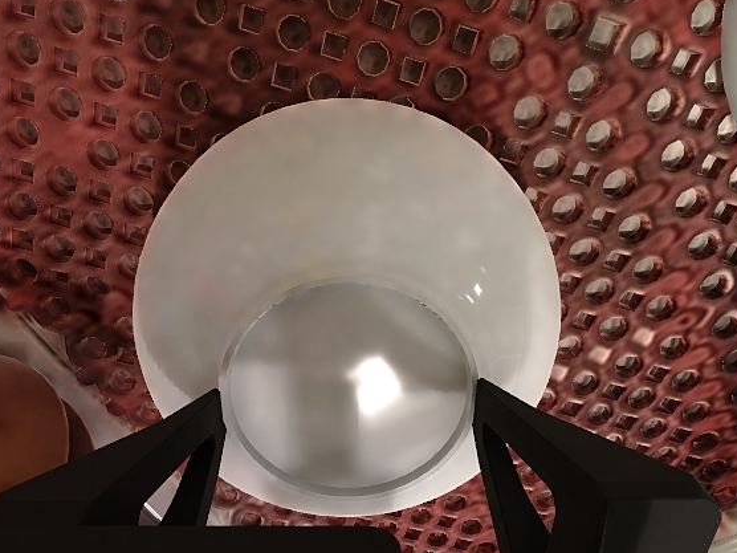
For this image, determine the depth of the red perforated mat @ (198,47).
201 millimeters, roughly.
Depth estimate for the spot at pixel (617,533), please.
About 87 millimeters from the camera.
Distance between the spot at pixel (707,382) and the red perforated mat @ (198,47) please
It's about 289 millimeters.
Estimate how far from the lens the spot at pixel (503,356) is.
It's about 164 millimeters away.
From this vantage point, how far off is the spot at pixel (681,4)?
Its depth is about 199 millimeters.
Range to the spot at pixel (562,162)?
Around 224 millimeters.
whether the spot at pixel (707,382) is farther from the viewer than the spot at pixel (51,56)
Write 1 for yes and 0 for no.
1
How far is the spot at pixel (681,4) from the spot at pixel (402,8)?
I get 105 millimeters.
